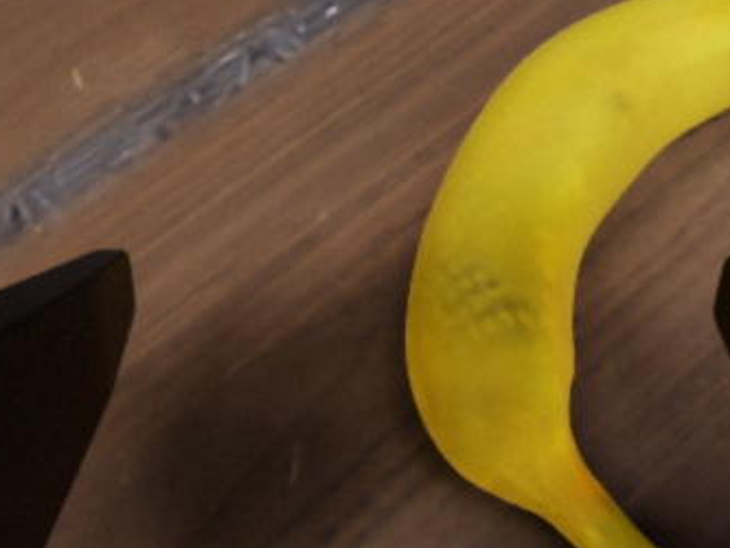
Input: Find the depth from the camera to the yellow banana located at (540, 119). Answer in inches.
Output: Looks like 6.3 in.
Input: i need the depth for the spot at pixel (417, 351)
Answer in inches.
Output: 5.9 in, roughly.
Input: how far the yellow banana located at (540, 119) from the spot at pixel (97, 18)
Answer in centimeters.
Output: Estimated: 14.9 cm.
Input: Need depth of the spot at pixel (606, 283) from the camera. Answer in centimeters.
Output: The spot at pixel (606, 283) sits about 18.1 cm away.
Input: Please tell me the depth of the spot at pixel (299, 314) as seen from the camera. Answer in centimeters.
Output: The spot at pixel (299, 314) sits about 18.6 cm away.
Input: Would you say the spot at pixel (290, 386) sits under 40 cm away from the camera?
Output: Yes.
